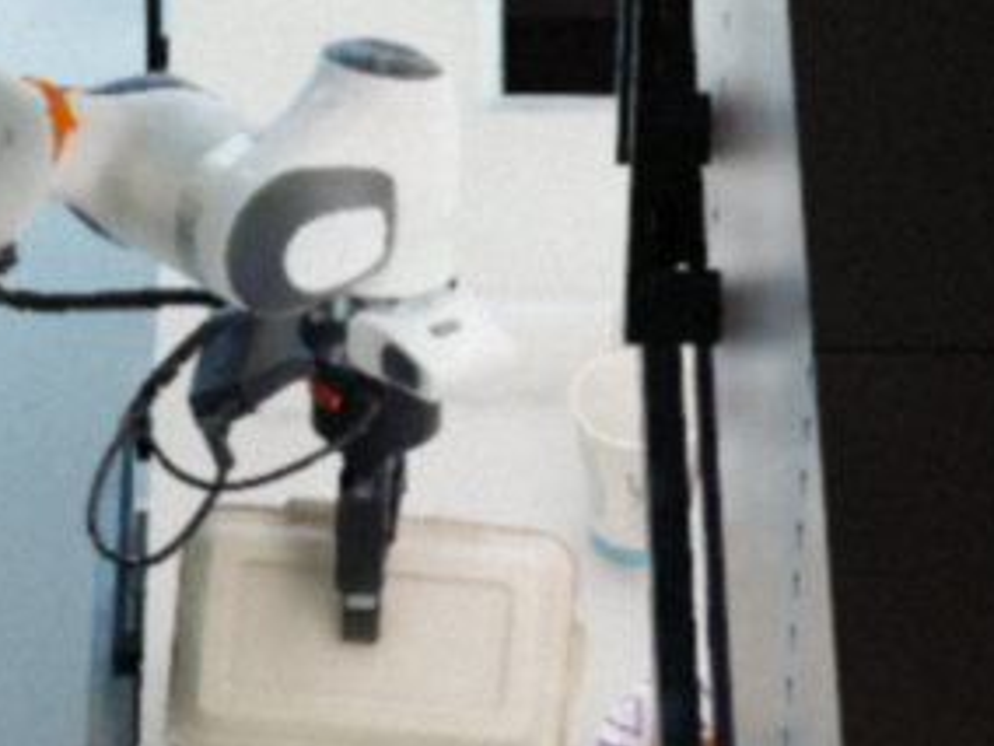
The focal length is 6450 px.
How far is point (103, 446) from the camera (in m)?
5.27
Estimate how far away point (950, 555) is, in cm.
191.9
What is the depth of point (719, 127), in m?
2.51
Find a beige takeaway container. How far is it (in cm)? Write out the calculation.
Location: (467, 653)
Edge pixels: (171, 633), (587, 670)
Size in the image = sqrt((587 - 171)^2 + (670 - 633)^2) = 418 px
True size ≈ 25.4 cm
Distance from the camera = focal length * true size / size in the image = 6450 * 25.4 / 418 = 391.9 cm
